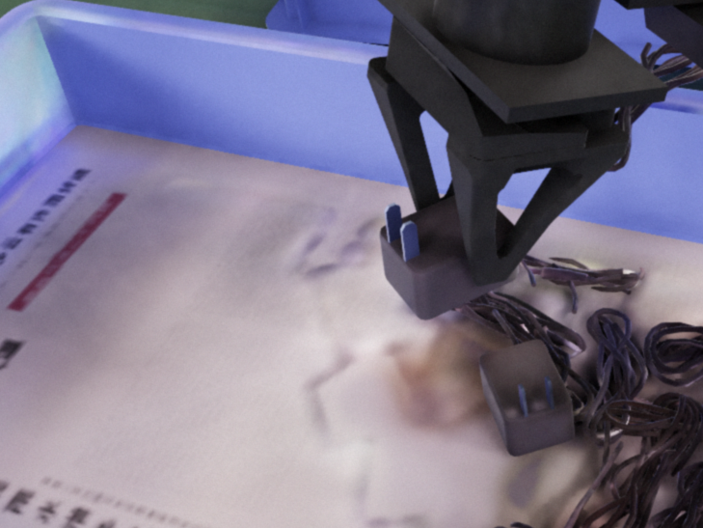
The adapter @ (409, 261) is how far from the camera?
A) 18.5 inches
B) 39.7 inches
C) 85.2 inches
A
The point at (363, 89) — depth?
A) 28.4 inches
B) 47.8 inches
A
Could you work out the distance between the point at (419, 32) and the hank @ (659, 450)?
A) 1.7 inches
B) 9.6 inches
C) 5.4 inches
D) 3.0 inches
B
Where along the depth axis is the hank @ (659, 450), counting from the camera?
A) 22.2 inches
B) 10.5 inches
A
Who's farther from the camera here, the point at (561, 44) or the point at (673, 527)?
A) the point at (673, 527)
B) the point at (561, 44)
A
